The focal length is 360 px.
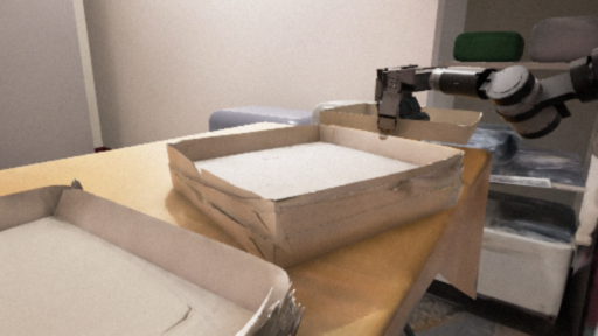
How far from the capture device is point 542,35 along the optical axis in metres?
1.227

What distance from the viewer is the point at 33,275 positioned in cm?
32.5

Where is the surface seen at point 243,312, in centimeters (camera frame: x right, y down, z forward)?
(-4.4, 11.4, 28.2)

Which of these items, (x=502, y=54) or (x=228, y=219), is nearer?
(x=228, y=219)

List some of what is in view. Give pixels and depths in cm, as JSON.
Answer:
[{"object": "tray", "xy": [285, 172], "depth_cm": 56.7}]

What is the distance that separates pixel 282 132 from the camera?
0.749m

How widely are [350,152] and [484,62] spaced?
3.000 ft

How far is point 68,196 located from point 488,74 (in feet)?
2.077

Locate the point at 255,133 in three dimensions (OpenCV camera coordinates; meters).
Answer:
(-0.088, -0.069, 0.716)

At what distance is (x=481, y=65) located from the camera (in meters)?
1.313

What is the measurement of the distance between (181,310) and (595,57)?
56.1 cm

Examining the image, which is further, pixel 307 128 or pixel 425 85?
pixel 307 128

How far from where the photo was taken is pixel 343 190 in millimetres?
385

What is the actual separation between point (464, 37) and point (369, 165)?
103.5 cm

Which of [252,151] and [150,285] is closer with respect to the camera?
[150,285]

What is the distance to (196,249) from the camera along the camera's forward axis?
1.096 feet

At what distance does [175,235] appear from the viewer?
35.3 centimetres

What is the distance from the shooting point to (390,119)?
72.6 centimetres
